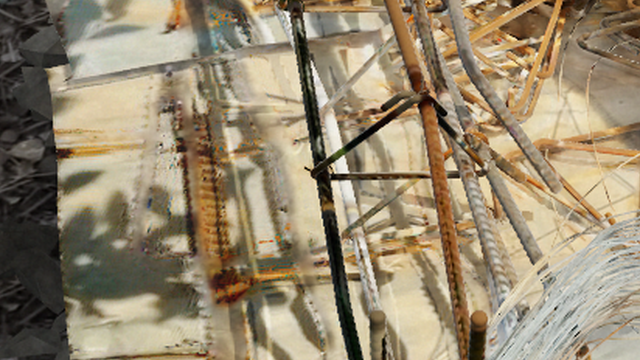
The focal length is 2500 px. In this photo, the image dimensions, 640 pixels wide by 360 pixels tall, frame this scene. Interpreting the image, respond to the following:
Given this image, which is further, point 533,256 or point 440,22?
point 440,22

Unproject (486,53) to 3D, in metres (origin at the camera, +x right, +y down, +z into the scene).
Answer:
(0.140, -0.106, 2.097)

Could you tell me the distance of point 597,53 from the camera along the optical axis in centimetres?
203.8

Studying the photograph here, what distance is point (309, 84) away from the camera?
6.101ft

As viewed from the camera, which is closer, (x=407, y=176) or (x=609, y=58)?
(x=407, y=176)

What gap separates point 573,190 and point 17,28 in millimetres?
1681

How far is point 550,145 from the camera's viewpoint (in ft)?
6.519

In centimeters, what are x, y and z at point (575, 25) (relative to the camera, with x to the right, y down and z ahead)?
(21.3, -12.9, 207.5)

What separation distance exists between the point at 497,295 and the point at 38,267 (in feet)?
4.939

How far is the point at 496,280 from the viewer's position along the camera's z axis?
1.710 m

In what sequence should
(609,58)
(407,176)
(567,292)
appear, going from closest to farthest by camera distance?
(567,292) → (407,176) → (609,58)

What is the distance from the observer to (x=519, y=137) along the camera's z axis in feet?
6.169

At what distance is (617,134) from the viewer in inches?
78.89

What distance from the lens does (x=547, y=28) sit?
2.031 meters

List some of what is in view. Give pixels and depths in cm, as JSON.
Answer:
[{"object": "silver tie wire coil", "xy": [550, 304], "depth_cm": 167.3}, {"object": "rusty rebar", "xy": [466, 328], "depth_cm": 154.2}]

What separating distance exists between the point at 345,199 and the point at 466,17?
0.820 feet

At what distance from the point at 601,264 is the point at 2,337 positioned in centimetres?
152.3

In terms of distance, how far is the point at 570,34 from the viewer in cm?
207.0
